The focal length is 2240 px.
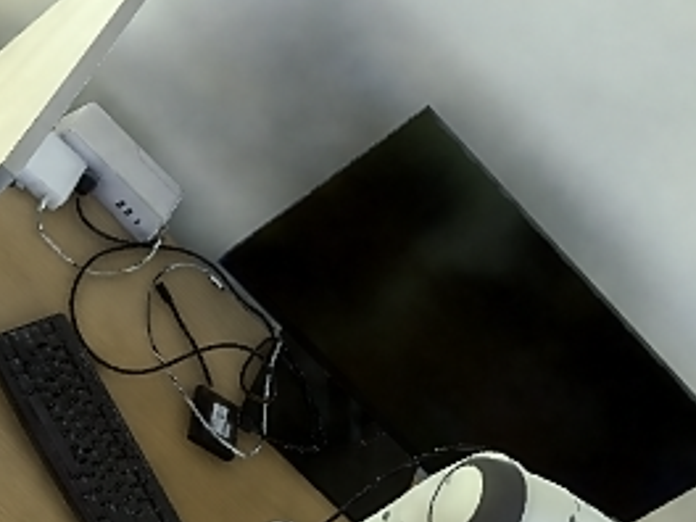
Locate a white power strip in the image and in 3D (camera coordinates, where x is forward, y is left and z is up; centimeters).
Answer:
(109, 148), at (292.8, 30.7, 14.4)

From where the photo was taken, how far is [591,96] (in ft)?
9.175

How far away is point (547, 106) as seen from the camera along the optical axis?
111.16 inches

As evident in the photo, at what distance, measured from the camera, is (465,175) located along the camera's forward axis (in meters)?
2.694

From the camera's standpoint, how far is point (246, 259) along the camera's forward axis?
2835 mm

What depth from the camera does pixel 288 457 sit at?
295.9cm

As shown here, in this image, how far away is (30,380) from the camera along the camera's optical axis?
267.2 centimetres

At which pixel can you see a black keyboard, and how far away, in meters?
(114, 475), 2.695 meters

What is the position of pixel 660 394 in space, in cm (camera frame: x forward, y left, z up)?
(279.4, -39.2, -16.7)

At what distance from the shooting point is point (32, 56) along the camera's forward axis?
255.4cm

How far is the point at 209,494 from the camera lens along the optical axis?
2.829 meters

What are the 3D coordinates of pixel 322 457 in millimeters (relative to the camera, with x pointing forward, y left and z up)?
(3005, 33, -263)
